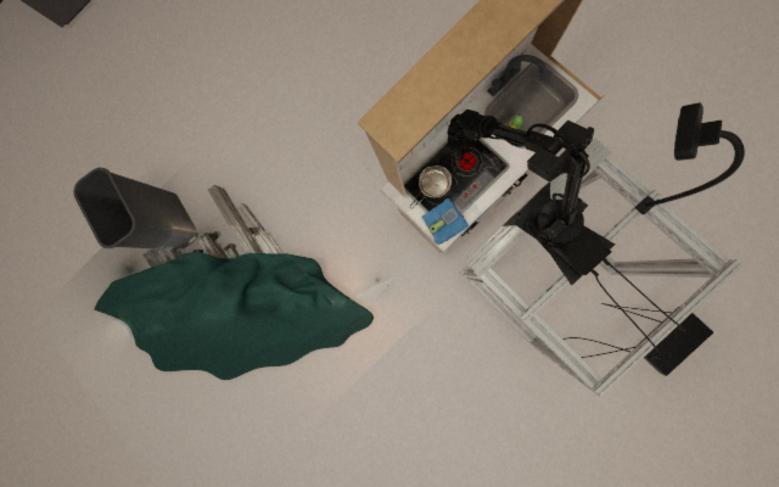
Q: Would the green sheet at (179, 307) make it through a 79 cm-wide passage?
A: Yes
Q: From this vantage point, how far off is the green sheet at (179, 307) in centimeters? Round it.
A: 154 cm
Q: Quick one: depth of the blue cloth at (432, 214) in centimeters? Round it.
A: 99 cm
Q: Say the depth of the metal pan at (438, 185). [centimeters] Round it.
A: 100 cm
